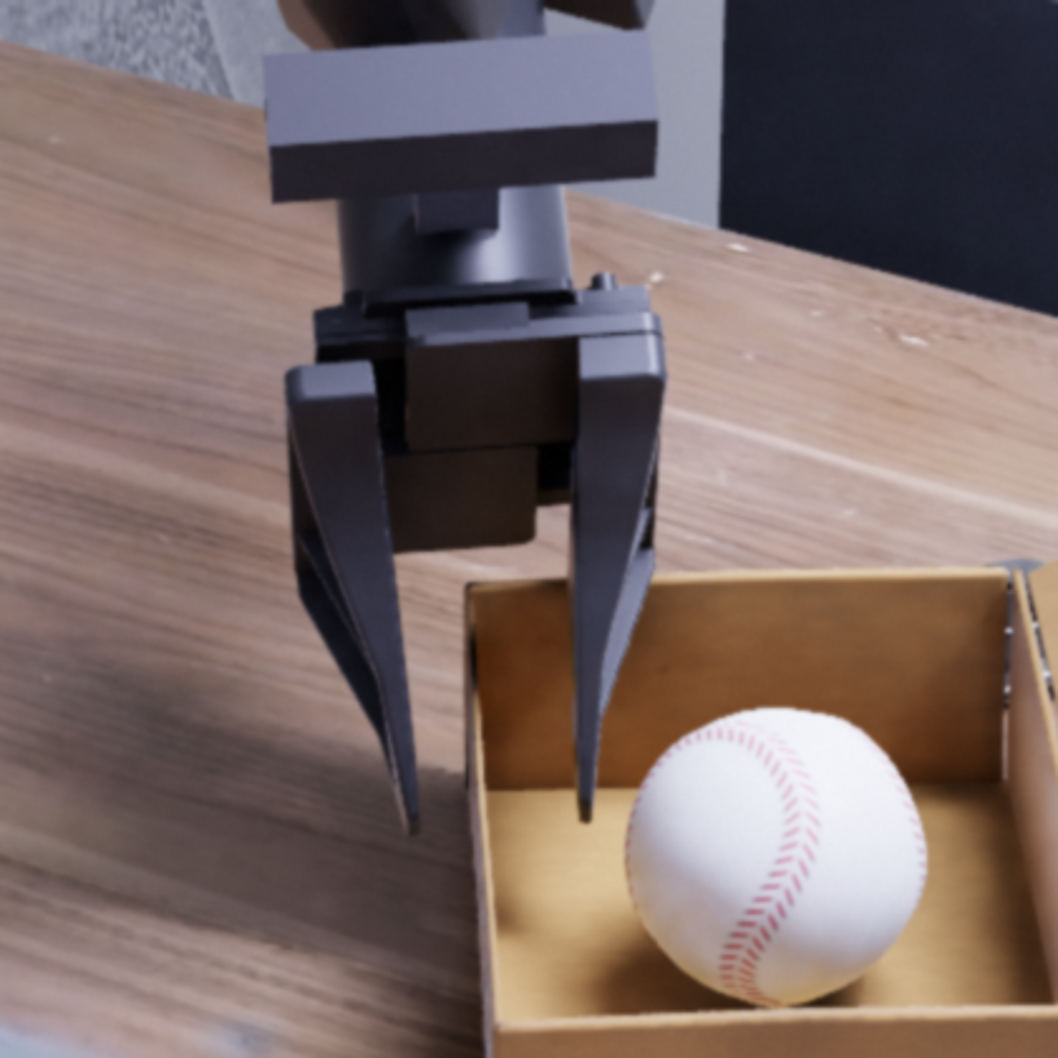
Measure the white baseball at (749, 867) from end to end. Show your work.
Actual size ≈ 7.1 cm
Edge pixels: (642, 921), (906, 789)
Size in the image = √((906 − 642)² + (921 − 789)²) = 295 px
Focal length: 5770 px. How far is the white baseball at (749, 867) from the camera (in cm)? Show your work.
Distance = focal length × actual size / size in the image = 5770 × 7.1 / 295 = 138.9 cm
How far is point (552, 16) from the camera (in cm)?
282.2
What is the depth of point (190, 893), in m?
1.45
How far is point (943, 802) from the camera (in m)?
1.48
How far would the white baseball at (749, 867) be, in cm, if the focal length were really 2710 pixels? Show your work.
Distance = focal length × actual size / size in the image = 2710 × 7.1 / 295 = 65.2 cm
